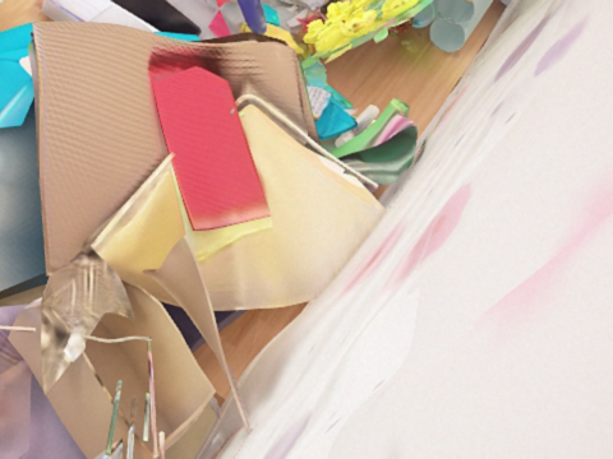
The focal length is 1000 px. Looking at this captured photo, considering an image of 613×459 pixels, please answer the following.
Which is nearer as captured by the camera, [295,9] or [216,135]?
[216,135]

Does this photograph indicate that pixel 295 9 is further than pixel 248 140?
Yes

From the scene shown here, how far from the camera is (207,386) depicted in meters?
0.91

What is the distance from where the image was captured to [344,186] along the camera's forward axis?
1148 mm

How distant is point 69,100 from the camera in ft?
3.49

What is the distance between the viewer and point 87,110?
106.9 cm

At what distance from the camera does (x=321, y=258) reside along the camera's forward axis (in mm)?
1093

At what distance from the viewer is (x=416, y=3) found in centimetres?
130.9

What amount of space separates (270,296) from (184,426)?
0.21 meters

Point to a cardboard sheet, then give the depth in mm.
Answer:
[308, 110], 1185 mm

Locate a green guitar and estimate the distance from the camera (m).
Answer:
(368, 24), 1.303 m

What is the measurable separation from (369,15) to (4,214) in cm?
54.4

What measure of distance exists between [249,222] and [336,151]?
0.19 metres

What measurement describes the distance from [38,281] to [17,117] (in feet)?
0.64

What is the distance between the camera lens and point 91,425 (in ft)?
2.94

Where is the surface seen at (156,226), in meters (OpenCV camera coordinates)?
(-0.155, -0.003, 1.037)

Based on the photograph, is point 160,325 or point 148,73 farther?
point 148,73

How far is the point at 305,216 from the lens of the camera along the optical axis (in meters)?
1.11

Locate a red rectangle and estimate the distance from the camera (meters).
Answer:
(217,149), 1.103 meters

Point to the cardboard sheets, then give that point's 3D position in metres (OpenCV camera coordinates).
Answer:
[97, 70], at (-0.227, -0.173, 1.093)

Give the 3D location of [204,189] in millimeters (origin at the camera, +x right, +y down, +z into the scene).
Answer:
(-109, -43, 1074)
